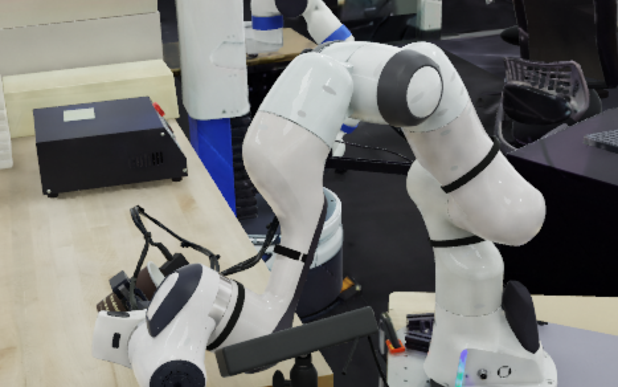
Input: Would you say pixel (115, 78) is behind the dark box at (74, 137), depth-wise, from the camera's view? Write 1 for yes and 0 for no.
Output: 1
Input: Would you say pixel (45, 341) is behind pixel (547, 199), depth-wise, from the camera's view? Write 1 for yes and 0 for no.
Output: 0
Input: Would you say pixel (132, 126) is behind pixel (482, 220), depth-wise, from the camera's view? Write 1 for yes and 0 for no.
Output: 1
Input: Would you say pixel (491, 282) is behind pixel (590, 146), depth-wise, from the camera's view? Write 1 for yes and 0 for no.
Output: 0
